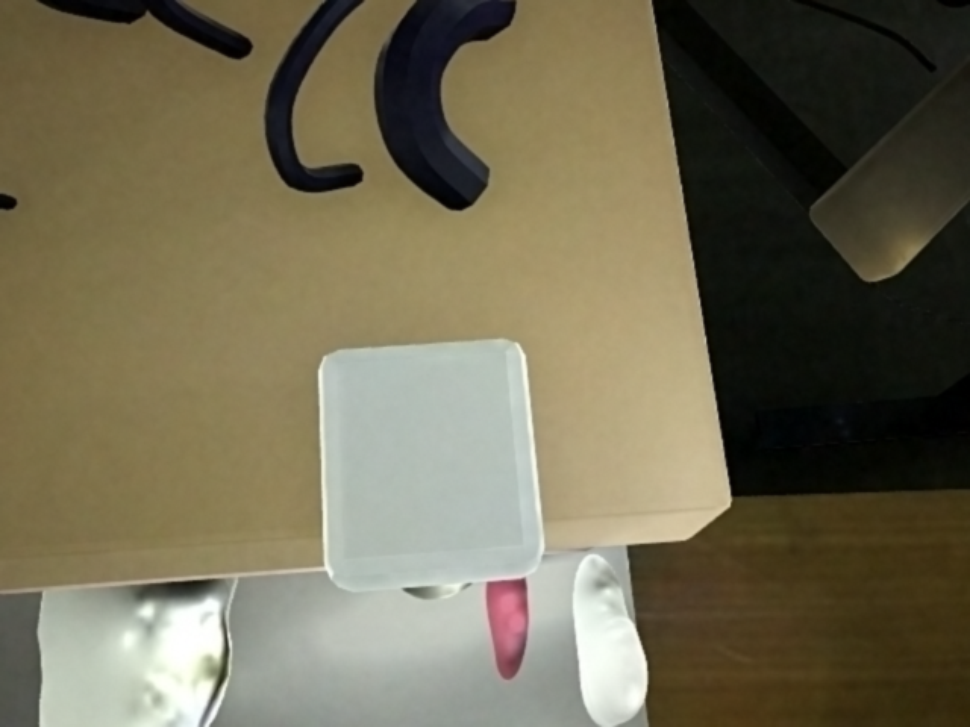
<question>80 mm of clearance, enough for the white block at column 393, row 464? Reply YES or NO.</question>
<answer>YES</answer>
